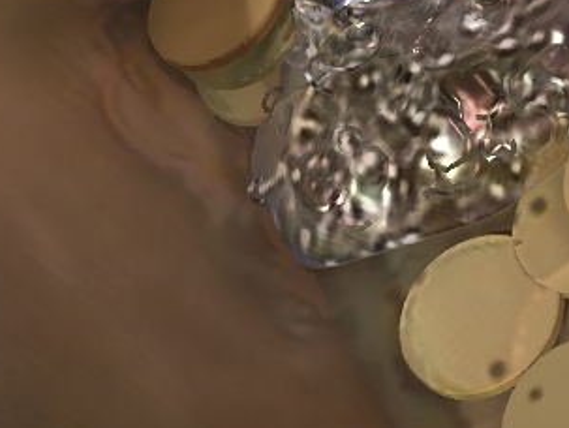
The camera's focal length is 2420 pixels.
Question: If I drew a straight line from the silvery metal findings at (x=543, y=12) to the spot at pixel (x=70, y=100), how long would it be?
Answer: 3.0 in

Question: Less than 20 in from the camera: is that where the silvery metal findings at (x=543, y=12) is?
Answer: yes

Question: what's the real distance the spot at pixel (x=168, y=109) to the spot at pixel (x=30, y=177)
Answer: 1.8 in

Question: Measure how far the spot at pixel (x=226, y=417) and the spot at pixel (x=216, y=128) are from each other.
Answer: 3.0 in

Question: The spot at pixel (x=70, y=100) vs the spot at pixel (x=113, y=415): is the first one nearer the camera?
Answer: no

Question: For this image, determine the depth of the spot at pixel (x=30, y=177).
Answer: 14.2 in

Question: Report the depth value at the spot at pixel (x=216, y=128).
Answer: 16.0 in

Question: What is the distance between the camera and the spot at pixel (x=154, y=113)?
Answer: 15.6 in

